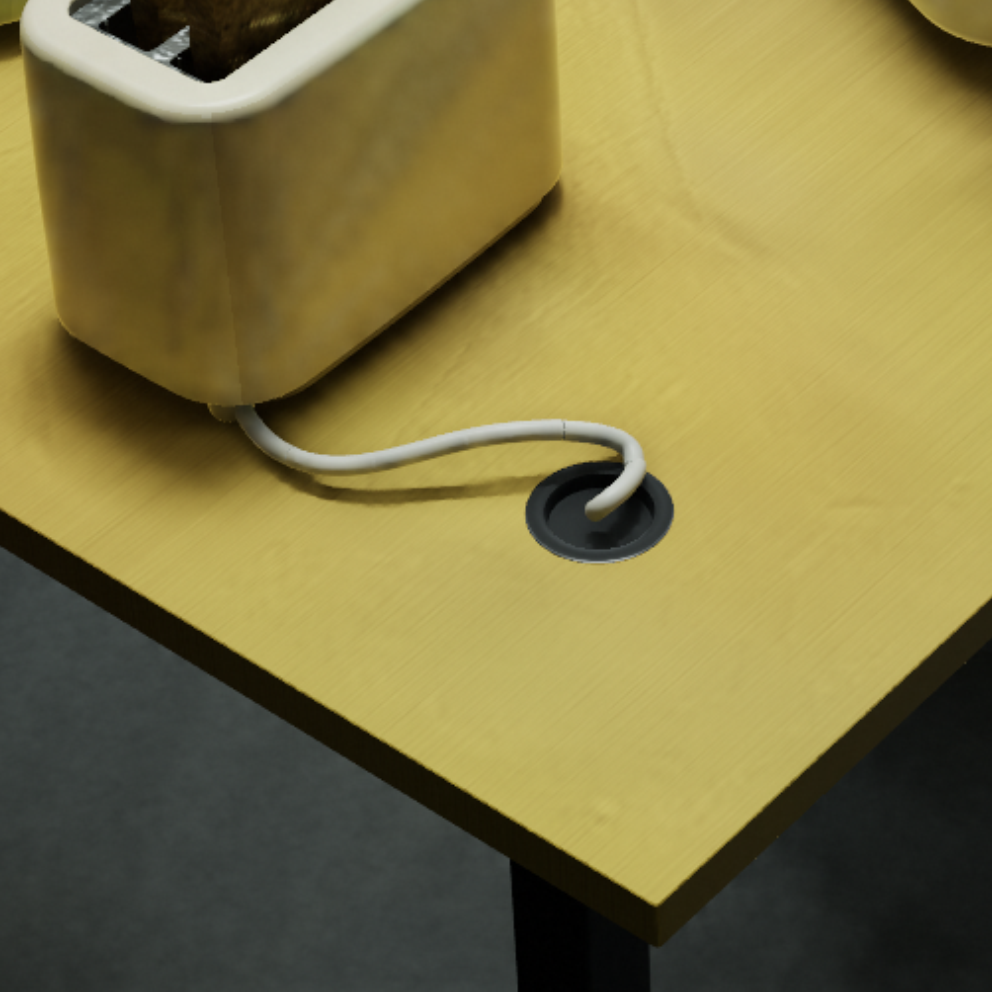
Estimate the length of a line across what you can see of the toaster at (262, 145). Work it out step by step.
Physical size: about 23.1 cm
Edges: (37, 177), (561, 103)
Apparent size = sqrt((561 - 37)^2 + (177 - 103)^2) = 529 px
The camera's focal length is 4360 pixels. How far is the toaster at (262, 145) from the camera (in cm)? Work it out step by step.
Distance = focal length * physical size / apparent size = 4360 * 23.1 / 529 = 190.4 cm
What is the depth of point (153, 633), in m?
1.731
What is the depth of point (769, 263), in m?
1.849
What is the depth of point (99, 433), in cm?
179.2
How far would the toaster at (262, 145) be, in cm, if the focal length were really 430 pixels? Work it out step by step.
Distance = focal length * physical size / apparent size = 430 * 23.1 / 529 = 18.8 cm
